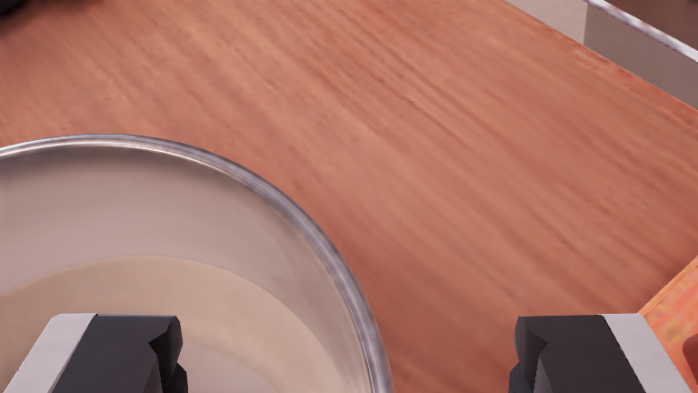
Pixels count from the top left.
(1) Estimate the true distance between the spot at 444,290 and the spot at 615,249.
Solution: 3.7 cm
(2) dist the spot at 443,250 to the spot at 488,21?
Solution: 7.4 cm
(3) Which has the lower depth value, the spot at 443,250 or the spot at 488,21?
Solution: The spot at 443,250
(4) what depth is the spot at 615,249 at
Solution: 15.5 cm
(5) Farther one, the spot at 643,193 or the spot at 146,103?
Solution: The spot at 146,103
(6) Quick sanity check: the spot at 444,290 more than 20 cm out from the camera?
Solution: Nope
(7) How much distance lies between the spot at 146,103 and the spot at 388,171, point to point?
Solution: 7.6 cm
